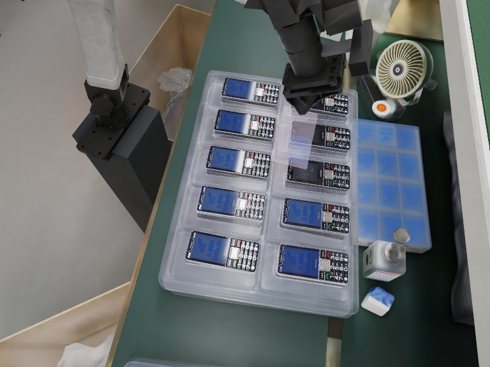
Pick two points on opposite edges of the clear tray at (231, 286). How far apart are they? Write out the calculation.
True size ≈ 31.7 cm
Edge pixels: (181, 176), (357, 203)
Size in the image = √((357 − 181)² + (203 − 176)²) = 178 px
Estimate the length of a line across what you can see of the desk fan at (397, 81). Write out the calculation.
True size ≈ 14.2 cm
Edge pixels: (376, 56), (415, 103)
Size in the image = √((415 − 376)² + (103 − 56)²) = 61 px
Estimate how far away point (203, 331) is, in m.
0.60
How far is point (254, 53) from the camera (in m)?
0.88
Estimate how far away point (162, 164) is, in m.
0.94
